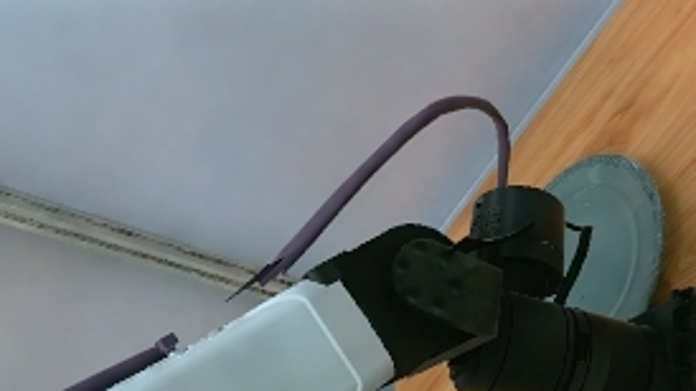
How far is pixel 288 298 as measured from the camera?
0.858ft

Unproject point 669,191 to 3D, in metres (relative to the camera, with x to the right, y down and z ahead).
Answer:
(0.270, -0.003, 0.488)

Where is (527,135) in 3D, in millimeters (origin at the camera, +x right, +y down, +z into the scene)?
(221, -72, 748)

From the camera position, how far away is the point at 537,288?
34.2cm

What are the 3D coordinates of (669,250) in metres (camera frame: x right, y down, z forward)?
(0.258, 0.044, 0.464)

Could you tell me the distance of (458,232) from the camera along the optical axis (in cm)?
81.8

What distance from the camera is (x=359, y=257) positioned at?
27.7 centimetres

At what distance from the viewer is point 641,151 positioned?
54.1cm

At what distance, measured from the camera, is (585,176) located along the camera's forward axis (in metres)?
0.580

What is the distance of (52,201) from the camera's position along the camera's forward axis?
34.17 inches

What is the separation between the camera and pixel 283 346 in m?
0.252

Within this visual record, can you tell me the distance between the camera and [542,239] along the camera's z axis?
336mm
